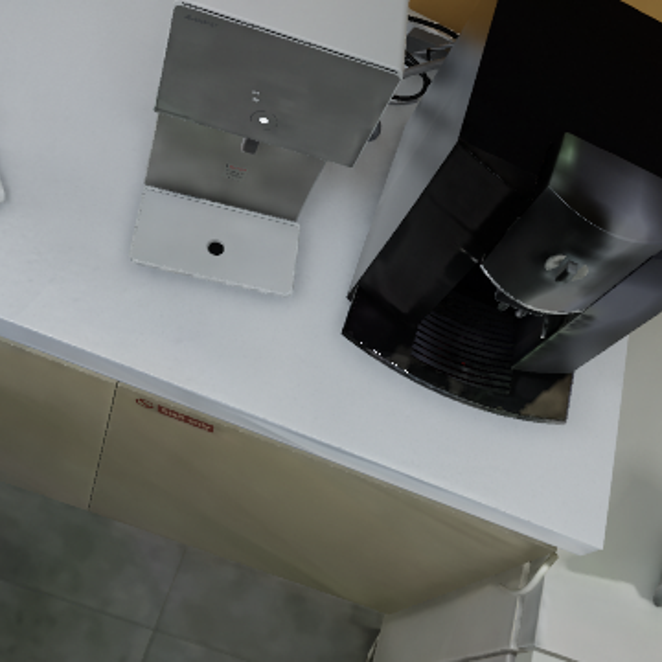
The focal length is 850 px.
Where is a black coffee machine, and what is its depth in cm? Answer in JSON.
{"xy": [506, 166], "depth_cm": 74.8}
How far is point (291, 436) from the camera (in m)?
0.93
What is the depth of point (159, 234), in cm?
92.3
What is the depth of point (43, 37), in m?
1.00
